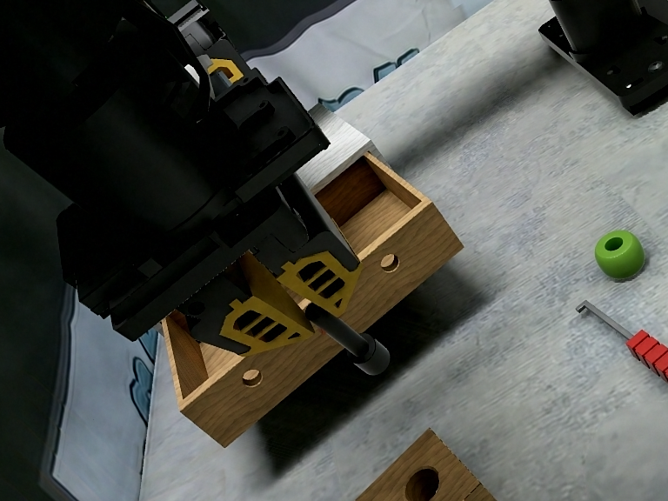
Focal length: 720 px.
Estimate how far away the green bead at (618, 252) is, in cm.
45.0
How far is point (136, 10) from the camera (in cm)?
22.0
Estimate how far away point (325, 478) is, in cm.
46.4
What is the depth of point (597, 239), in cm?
48.3
